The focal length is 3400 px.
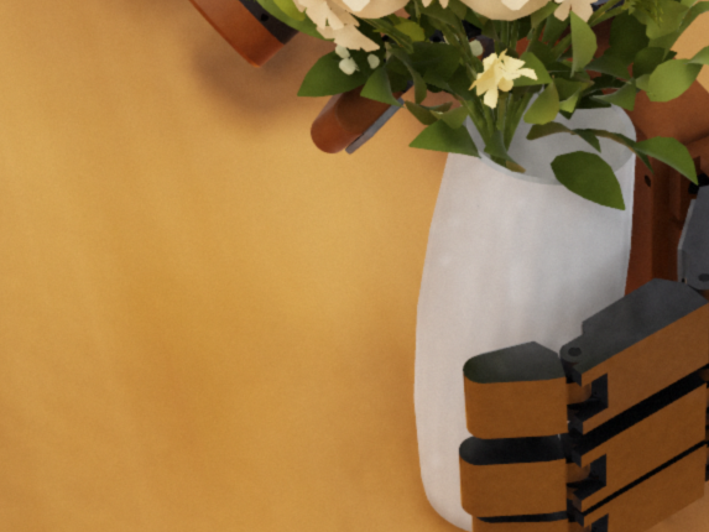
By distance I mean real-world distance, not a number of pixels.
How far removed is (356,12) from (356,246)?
32.7 centimetres

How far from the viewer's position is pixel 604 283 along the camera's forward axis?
1302 mm

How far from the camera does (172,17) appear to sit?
5.424 ft

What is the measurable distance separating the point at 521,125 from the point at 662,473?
0.15m

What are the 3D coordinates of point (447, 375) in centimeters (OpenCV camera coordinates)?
(3.6, 4.3, 133.1)

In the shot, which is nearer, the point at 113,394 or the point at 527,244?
the point at 527,244

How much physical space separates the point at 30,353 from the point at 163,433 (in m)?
0.07

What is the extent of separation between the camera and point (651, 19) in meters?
1.22

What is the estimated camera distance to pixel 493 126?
1.29 meters

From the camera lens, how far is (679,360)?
1.28 meters

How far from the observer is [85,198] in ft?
5.05

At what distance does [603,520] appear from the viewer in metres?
1.32

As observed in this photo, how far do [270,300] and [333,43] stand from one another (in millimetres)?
199

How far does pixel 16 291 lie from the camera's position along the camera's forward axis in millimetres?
1484

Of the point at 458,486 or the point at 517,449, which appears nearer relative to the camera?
the point at 517,449

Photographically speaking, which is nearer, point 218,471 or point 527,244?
point 527,244

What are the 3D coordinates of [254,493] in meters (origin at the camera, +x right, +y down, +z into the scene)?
(-0.041, 0.093, 1.397)
